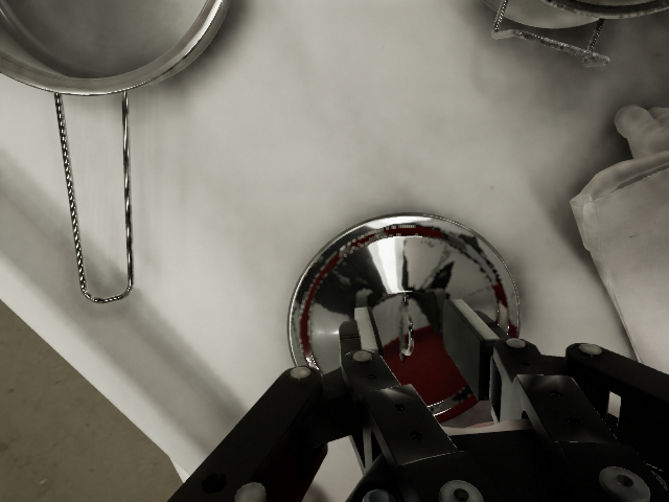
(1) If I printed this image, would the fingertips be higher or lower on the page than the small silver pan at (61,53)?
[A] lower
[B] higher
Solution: [A] lower
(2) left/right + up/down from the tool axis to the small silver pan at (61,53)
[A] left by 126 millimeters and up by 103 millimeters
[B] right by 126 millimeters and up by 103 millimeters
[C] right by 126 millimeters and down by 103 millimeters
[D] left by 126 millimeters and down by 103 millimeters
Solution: [A] left by 126 millimeters and up by 103 millimeters
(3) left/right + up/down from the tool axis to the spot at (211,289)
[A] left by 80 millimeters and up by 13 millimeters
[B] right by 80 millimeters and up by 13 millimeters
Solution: [A] left by 80 millimeters and up by 13 millimeters
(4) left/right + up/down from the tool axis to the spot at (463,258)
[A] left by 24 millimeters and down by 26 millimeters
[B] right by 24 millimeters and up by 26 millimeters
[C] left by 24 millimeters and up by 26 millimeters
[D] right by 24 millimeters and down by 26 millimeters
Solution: [B] right by 24 millimeters and up by 26 millimeters
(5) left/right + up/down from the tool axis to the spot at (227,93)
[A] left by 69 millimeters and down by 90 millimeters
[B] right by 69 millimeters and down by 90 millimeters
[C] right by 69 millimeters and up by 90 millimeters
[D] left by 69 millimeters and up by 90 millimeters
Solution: [D] left by 69 millimeters and up by 90 millimeters
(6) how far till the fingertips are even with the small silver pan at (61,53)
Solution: 12 millimeters
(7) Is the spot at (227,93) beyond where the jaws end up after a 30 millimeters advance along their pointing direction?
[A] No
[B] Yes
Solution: [A] No
